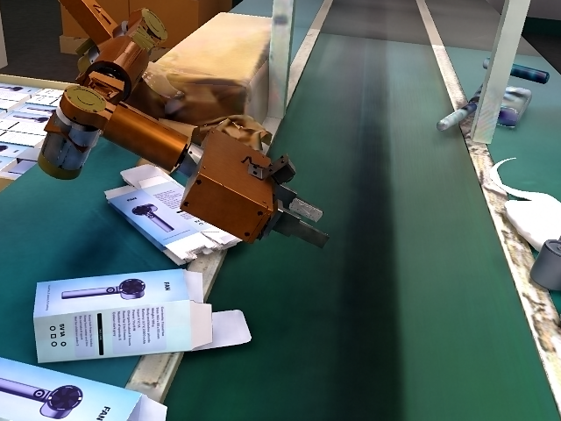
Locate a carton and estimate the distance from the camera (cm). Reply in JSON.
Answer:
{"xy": [181, 323], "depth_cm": 63.3}

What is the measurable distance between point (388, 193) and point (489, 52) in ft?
4.249

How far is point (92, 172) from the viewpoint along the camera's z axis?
99.5 centimetres

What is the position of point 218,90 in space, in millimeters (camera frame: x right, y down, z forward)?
(-112, -217, 1064)

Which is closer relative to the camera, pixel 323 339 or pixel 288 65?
pixel 323 339

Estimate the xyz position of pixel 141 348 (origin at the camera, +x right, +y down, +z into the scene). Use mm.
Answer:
(-149, 148, 625)

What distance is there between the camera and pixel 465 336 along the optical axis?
723 millimetres

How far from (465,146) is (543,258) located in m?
0.513

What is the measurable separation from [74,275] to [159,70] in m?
0.487

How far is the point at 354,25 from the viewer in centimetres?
232.8

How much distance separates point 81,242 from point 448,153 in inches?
30.73

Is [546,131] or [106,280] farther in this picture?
[546,131]

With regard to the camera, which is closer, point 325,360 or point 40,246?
point 325,360

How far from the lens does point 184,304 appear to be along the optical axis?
633 millimetres

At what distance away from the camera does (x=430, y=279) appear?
82.4 centimetres

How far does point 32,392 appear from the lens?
499mm

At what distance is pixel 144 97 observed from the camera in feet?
3.520

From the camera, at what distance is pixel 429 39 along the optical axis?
2.201 meters
